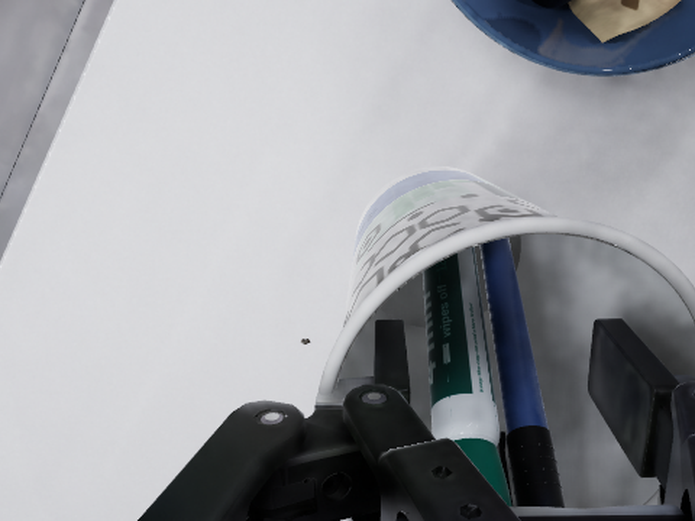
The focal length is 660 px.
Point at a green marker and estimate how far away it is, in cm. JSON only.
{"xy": [455, 400], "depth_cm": 16.6}
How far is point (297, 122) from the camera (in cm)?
32.0
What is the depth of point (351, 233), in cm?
34.3
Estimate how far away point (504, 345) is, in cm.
18.7
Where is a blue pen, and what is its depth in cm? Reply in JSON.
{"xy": [516, 353], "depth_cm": 18.4}
